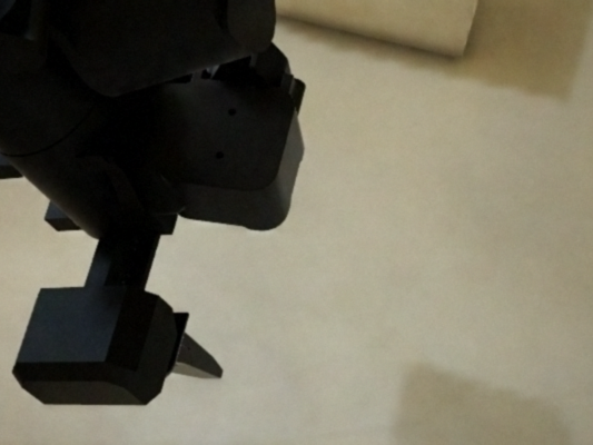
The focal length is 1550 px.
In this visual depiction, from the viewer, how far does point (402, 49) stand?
936 millimetres

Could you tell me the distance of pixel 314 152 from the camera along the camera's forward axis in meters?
0.90

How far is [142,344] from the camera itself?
23.47 inches

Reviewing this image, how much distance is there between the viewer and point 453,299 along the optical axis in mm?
858

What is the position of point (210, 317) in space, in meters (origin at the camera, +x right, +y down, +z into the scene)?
(-0.047, 0.052, 0.851)

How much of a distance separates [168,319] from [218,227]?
0.881ft

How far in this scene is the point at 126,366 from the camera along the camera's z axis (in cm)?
59.1

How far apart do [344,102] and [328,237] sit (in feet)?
0.30

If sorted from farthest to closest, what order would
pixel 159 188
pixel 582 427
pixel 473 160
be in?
1. pixel 473 160
2. pixel 582 427
3. pixel 159 188

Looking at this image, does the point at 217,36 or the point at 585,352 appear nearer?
the point at 217,36

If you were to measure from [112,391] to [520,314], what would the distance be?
1.056ft

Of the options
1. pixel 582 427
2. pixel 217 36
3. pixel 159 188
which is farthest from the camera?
pixel 582 427

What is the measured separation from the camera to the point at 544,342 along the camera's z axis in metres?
0.85

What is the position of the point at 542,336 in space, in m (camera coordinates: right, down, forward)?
(0.135, 0.062, 0.849)

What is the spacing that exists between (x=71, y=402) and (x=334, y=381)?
241 millimetres

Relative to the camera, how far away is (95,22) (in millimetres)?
531

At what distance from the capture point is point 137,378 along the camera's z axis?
23.36 inches

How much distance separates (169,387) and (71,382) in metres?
0.23

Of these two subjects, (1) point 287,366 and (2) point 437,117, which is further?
(2) point 437,117

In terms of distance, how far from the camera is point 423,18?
35.76 inches

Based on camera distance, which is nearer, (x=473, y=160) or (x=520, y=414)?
(x=520, y=414)

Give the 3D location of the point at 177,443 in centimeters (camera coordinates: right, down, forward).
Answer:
(-6.3, 11.6, 81.6)

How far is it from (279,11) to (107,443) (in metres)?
0.29
